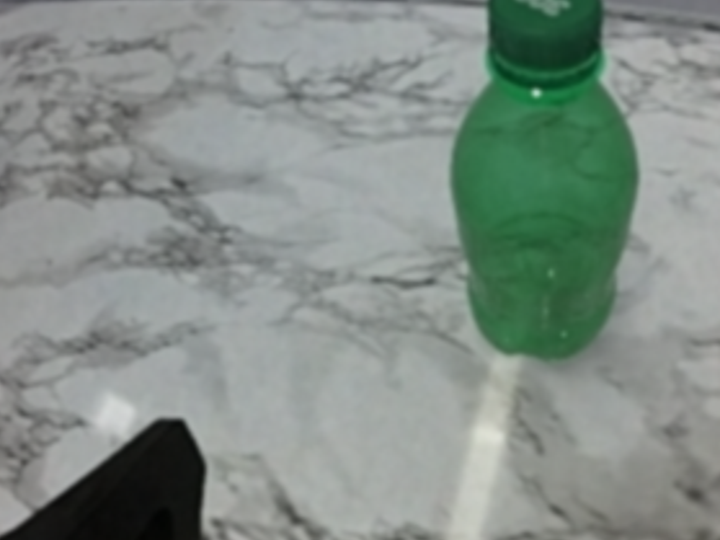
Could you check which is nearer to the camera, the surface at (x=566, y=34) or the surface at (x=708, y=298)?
The nearer one is the surface at (x=566, y=34).
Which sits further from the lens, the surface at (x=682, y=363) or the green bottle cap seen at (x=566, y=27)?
The surface at (x=682, y=363) is more distant.
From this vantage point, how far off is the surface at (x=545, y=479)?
It's about 23.2 cm away.
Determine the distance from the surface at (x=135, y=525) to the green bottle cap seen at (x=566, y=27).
They're about 13.2 cm apart.
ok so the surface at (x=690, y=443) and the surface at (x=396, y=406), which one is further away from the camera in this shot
The farther one is the surface at (x=396, y=406).
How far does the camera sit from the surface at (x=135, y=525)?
Roughly 8.2 cm.
